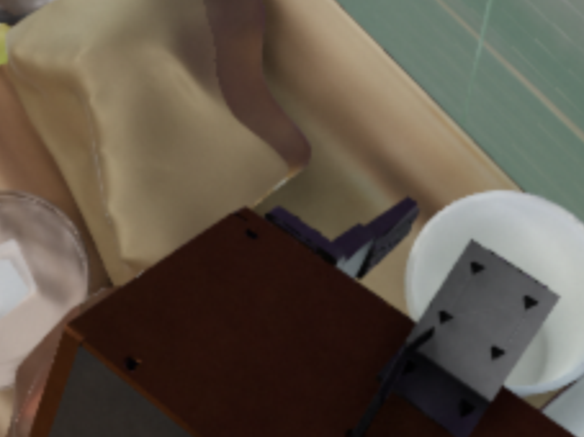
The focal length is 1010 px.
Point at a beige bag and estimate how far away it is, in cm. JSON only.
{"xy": [160, 80], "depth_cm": 42.4}
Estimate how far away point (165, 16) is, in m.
0.437
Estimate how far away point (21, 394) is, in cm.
38.6
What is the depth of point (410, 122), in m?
0.468
